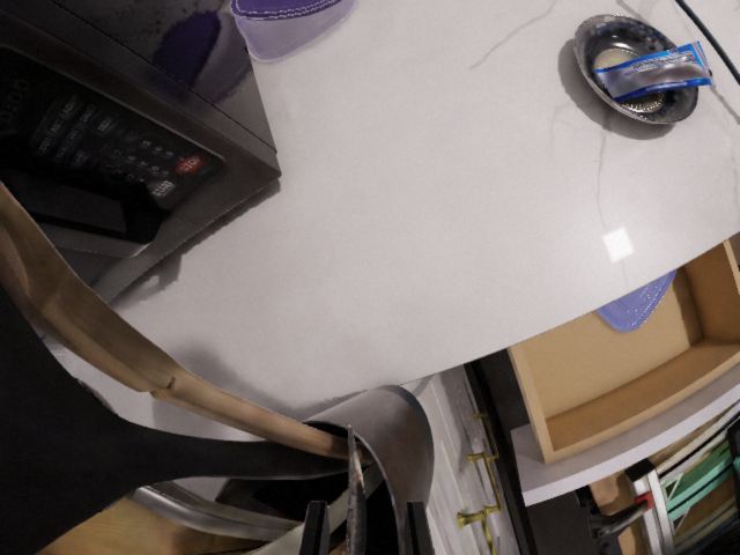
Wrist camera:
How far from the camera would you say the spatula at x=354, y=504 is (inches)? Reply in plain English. The spatula at x=354, y=504 is at a depth of 3.9 in.
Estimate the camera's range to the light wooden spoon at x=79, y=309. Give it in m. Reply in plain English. Looking through the camera, the light wooden spoon at x=79, y=309 is about 0.062 m away.
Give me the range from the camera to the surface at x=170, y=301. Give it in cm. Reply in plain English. The estimated depth of the surface at x=170, y=301 from the camera is 37.6 cm.
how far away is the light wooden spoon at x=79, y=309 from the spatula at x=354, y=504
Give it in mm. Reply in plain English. Measured point to point, the spatula at x=354, y=504 and the light wooden spoon at x=79, y=309 are 102 mm apart.
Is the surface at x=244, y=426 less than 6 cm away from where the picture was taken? no
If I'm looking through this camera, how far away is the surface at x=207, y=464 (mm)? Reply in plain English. The surface at x=207, y=464 appears at a camera distance of 91 mm.
